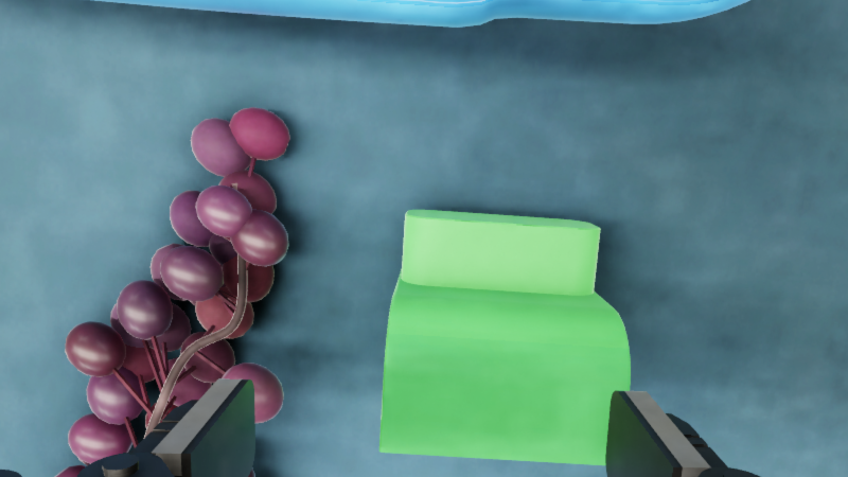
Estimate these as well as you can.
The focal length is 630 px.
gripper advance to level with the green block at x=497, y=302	2.8 centimeters
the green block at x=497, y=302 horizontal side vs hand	right
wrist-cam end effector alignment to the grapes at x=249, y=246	5.6 centimeters left, then 3.2 centimeters up
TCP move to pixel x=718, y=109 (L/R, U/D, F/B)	9.6 centimeters right, then 7.4 centimeters up, then 7.6 centimeters forward
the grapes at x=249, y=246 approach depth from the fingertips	5.1 centimeters
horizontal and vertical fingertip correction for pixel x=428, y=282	0.1 centimeters left, then 2.2 centimeters up
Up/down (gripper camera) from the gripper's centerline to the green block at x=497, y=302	up
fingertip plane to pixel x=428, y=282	4.4 centimeters
